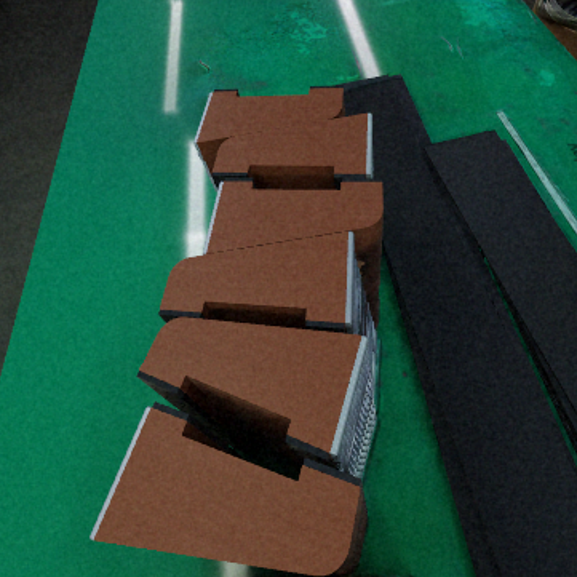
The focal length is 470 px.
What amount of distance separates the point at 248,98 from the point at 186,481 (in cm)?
36.2

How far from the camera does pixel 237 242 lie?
0.416 metres

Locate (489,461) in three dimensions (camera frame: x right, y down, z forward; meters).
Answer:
(0.190, 0.148, 0.526)

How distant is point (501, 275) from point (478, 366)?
0.112 metres

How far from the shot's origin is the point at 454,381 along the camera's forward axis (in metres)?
0.558

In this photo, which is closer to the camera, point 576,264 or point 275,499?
point 275,499

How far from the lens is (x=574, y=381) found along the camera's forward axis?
0.538 metres

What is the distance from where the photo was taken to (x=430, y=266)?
0.612 m

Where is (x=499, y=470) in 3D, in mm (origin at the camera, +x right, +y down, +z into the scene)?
(197, 155, 522)

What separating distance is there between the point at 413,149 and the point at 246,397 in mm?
483

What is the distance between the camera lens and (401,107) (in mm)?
732

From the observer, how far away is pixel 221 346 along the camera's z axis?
1.249ft

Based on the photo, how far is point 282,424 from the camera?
0.392 m

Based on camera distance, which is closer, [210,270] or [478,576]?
[210,270]

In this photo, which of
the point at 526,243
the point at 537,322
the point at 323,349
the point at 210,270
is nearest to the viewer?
the point at 323,349

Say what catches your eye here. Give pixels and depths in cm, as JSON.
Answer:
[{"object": "brown block", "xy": [296, 381], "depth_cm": 36.3}]

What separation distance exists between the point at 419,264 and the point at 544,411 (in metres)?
0.189

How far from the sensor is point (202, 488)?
345mm
